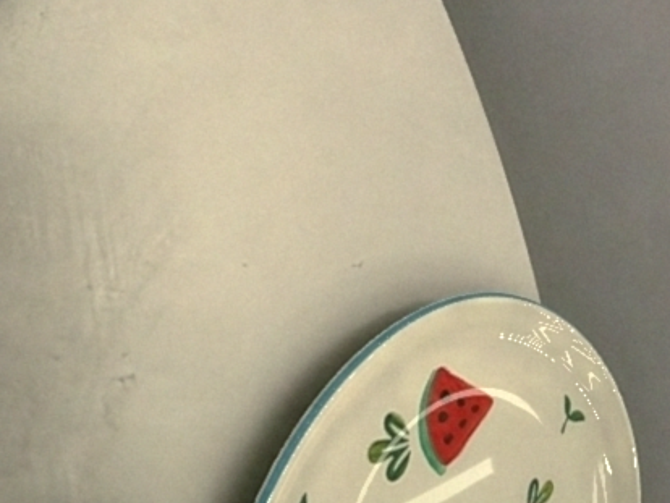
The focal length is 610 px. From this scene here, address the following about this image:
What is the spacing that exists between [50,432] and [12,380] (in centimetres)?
1.7

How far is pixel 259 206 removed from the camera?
0.197 m

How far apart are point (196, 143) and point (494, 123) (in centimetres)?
23.1

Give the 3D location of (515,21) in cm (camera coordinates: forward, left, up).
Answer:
(33.8, -11.2, 12.9)

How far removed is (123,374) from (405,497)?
10.1cm

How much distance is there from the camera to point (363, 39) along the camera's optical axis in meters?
0.245

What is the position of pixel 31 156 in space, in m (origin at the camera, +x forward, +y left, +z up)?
(0.157, 0.086, 0.026)

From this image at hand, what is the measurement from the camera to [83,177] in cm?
16.5

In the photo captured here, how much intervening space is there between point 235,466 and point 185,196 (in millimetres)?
83

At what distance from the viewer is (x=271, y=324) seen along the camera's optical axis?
7.48 inches

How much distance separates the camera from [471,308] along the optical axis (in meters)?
0.211

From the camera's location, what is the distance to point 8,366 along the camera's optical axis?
0.467 ft

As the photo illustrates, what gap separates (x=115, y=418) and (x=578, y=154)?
27.3 cm

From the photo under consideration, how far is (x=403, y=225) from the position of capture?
0.759 ft

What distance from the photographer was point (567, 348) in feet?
0.798

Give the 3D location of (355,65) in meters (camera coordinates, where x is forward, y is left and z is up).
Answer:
(0.238, -0.010, 0.073)

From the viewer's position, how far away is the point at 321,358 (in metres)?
0.198
